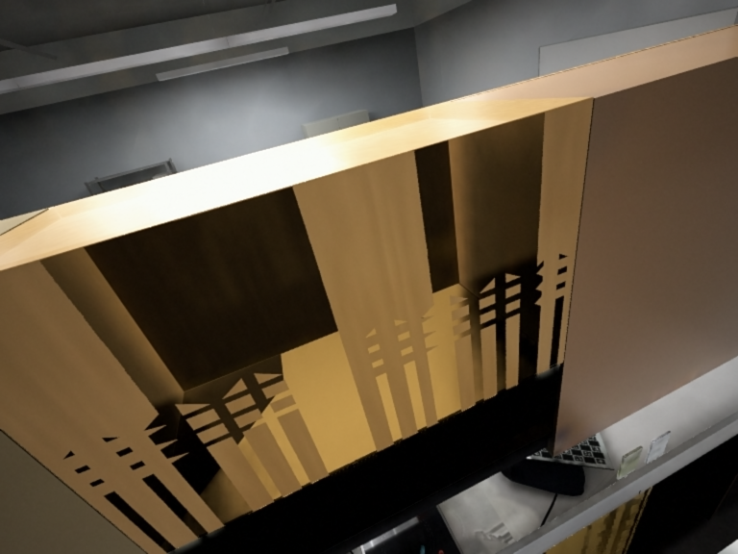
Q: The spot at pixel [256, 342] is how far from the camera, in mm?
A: 809
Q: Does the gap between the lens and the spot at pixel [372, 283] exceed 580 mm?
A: nope
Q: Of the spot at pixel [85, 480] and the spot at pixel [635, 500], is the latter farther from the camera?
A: yep
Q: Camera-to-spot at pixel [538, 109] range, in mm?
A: 427
